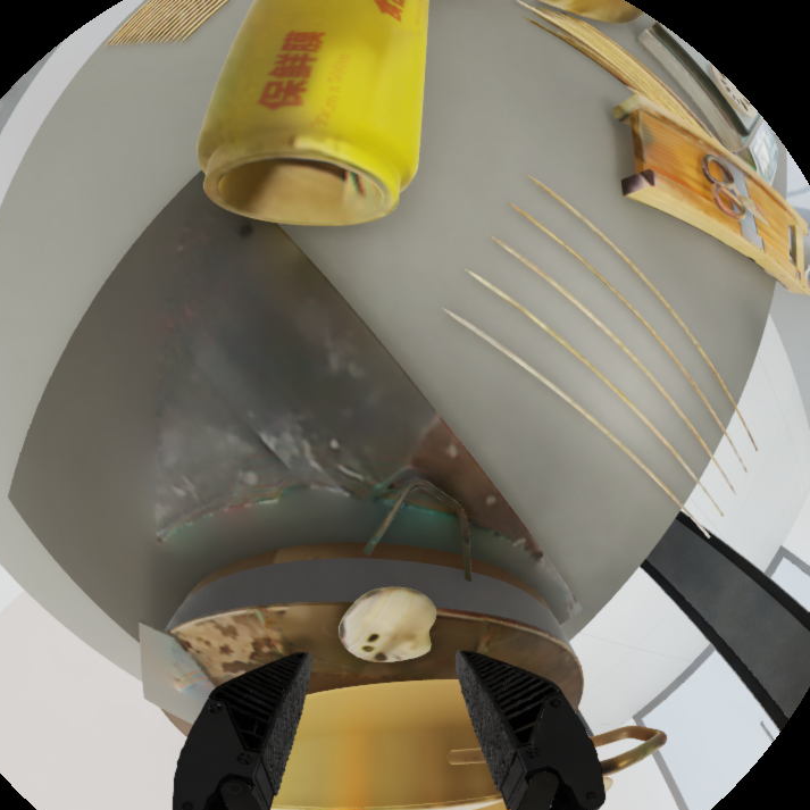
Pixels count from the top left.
How far off are the gripper fingertips from the dark cutting board at pixel (225,368)?
=> Approx. 178mm.
How far must the fingertips go to be at the spot at (51,454)?
=> Approx. 308mm.
How much must you move, and which ways, to put your fingers on the spot at (370,601)?
=> Left 6mm, up 21mm, forward 15mm.
i need the depth for the spot at (406,699)
=> Approx. 164mm.
Is the spot at (406,699) within 30mm of the gripper's line of approach? Yes or no?
=> No.
